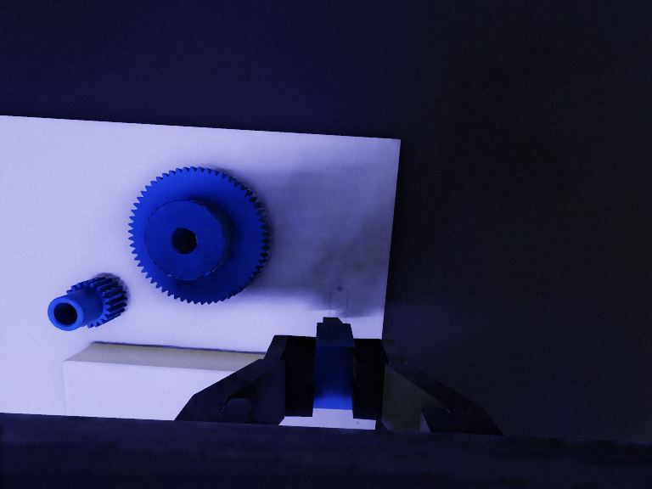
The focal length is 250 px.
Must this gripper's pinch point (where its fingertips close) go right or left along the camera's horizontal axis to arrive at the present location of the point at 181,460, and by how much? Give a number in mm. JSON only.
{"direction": "left", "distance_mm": 21}

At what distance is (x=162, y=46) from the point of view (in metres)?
0.118

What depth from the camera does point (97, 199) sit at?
0.122m

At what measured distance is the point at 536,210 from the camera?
0.126 m

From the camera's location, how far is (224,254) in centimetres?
10.7

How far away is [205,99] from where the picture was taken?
121mm

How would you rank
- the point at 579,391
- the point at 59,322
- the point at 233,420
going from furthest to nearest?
1. the point at 579,391
2. the point at 59,322
3. the point at 233,420

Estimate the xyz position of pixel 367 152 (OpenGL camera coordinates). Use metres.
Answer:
(0.019, 0.043, -0.117)

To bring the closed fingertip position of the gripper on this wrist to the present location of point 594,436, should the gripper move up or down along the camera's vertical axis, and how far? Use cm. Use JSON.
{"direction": "down", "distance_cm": 6.8}

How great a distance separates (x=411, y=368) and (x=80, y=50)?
0.633ft

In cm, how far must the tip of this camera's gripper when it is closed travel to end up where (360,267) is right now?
4.6

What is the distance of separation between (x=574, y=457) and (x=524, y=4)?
0.547ft

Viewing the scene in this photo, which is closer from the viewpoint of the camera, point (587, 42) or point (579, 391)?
point (587, 42)

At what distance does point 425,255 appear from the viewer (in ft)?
0.425

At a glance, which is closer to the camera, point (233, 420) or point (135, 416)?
point (233, 420)

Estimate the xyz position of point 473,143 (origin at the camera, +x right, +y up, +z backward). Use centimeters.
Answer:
(7.1, 4.8, -12.2)

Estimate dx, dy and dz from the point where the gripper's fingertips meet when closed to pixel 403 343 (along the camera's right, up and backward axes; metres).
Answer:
(0.039, -0.014, -0.045)

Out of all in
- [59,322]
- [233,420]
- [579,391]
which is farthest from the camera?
[579,391]

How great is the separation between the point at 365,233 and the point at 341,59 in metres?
0.081

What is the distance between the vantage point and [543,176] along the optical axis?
0.123m

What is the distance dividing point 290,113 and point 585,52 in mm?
138

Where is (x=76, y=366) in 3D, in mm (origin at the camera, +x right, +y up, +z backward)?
(-117, -57, -119)

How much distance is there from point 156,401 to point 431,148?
0.179 m

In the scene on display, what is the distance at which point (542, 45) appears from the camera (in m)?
0.116

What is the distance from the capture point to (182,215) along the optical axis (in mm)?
102

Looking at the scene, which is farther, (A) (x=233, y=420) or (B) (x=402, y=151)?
(B) (x=402, y=151)

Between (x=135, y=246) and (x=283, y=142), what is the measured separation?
0.270ft
